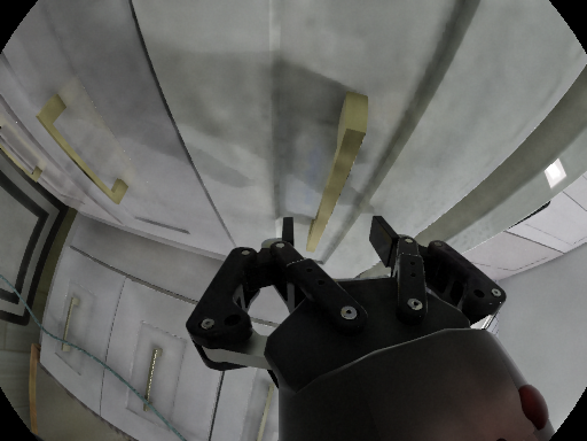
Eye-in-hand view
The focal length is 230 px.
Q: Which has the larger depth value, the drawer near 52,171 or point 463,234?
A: The drawer near 52,171.
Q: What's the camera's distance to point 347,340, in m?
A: 0.068 m.
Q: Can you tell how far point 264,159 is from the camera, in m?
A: 0.138 m.
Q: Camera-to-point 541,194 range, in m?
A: 0.084 m.
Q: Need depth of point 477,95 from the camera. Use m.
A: 0.064 m.
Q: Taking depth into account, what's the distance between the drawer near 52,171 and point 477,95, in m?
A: 0.497 m.
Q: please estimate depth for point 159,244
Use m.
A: 0.480 m.
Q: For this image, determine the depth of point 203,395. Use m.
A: 0.332 m.
